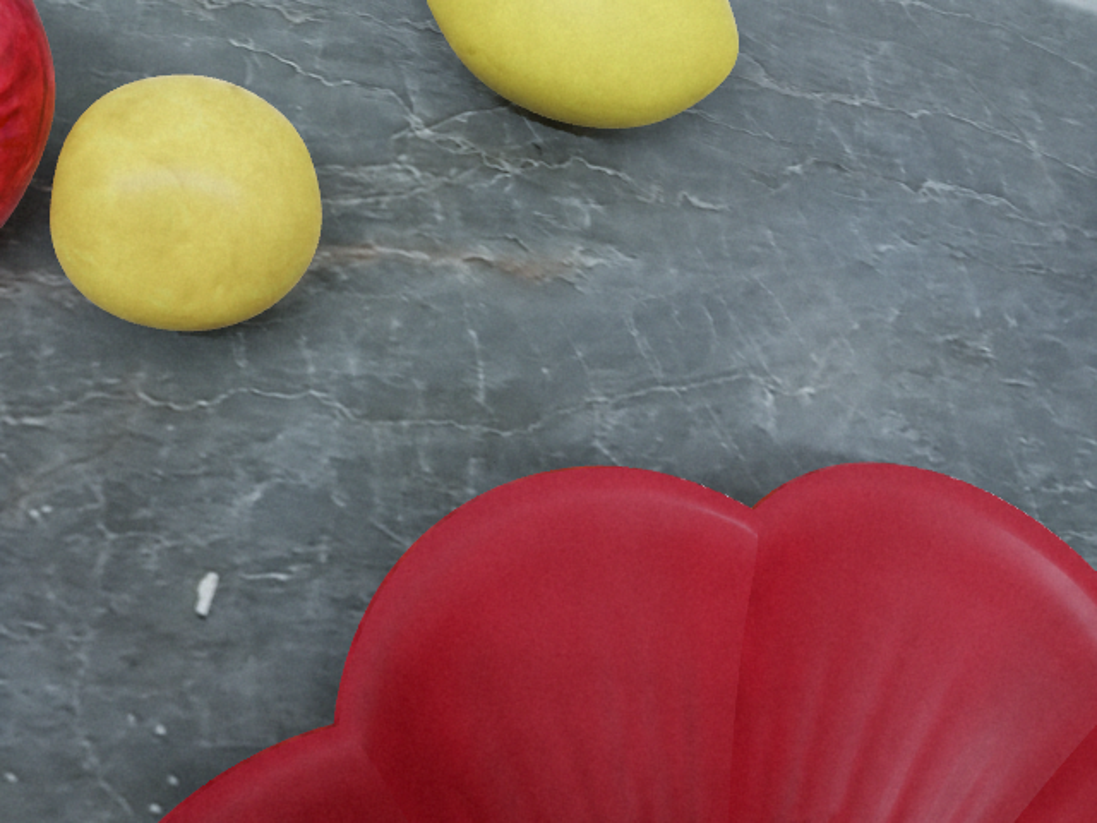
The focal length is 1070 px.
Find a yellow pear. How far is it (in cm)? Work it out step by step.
Location: (227, 244)
Endpoints: (51, 203), (320, 203)
Size in the image = 320 - 51 = 269 px
True size ≈ 5.3 cm
Depth = focal length × true size / size in the image = 1070 × 5.3 / 269 = 21.1 cm
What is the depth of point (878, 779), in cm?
22.3
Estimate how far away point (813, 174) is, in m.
0.349
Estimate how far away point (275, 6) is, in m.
0.317
